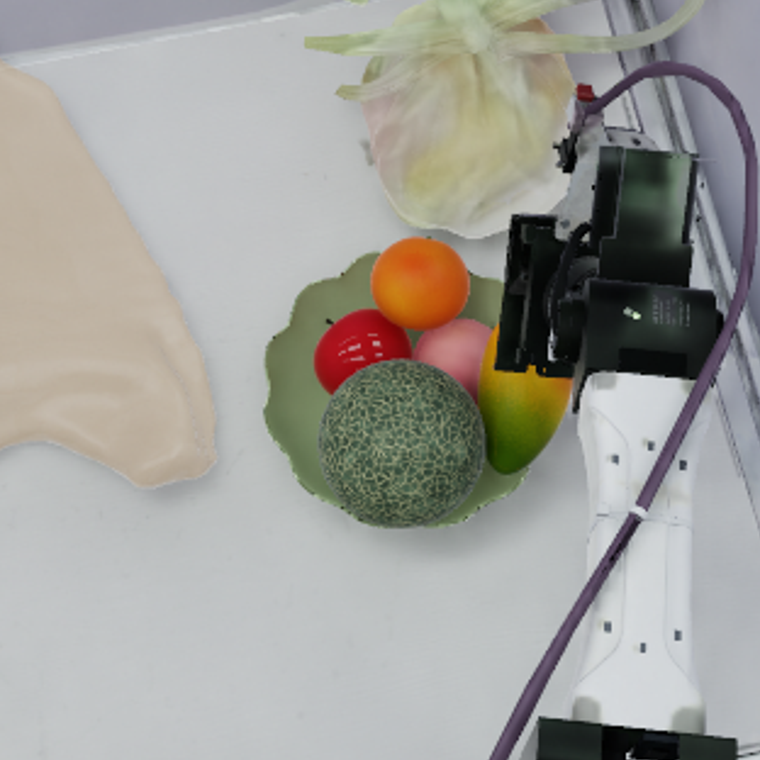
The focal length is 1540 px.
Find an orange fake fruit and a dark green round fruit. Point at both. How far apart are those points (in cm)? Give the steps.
Orange fake fruit: pixel (429, 276), depth ≈ 115.0 cm
Dark green round fruit: pixel (393, 432), depth ≈ 108.6 cm
Offset in the image plane ≈ 11.7 cm
Depth offset = 115.0 - 108.6 = 6.4 cm
Total distance = sqrt(offset in the image plane^2 + depth offset^2) = sqrt(11.7^2 + 6.4^2) = 13.3 cm
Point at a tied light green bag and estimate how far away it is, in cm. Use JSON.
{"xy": [464, 54], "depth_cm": 121.9}
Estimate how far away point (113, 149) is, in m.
1.32
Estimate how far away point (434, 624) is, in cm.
119.0
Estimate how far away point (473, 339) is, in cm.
117.3
